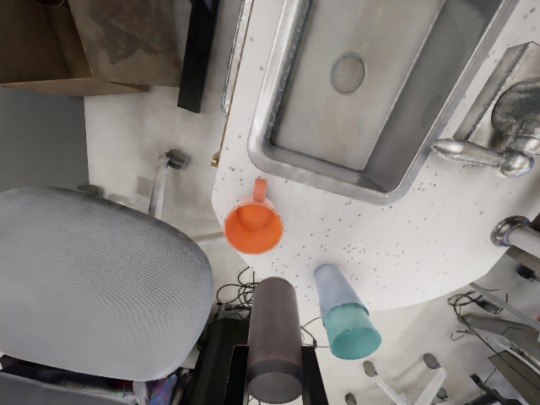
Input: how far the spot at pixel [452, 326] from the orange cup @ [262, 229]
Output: 157.1 centimetres
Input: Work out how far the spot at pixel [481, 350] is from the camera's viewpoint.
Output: 127.1 centimetres
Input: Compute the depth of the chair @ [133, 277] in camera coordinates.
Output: 37.4 centimetres
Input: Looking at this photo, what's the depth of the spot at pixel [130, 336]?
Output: 42.5 centimetres
